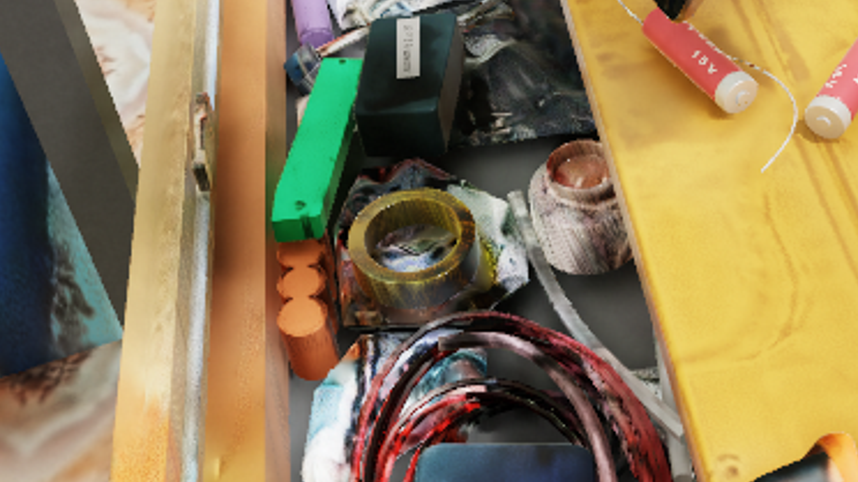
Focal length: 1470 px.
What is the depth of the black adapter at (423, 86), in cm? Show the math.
True size ≈ 4.8 cm
Edge pixels: (360, 74), (458, 94)
Apparent size = √((458 - 360)² + (94 - 74)²) = 100 px
Depth = focal length · true size / apparent size = 1470 · 4.8 / 100 = 70.6 cm
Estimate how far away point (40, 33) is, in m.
0.919
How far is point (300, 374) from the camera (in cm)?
61.4
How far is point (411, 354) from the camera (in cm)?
61.0
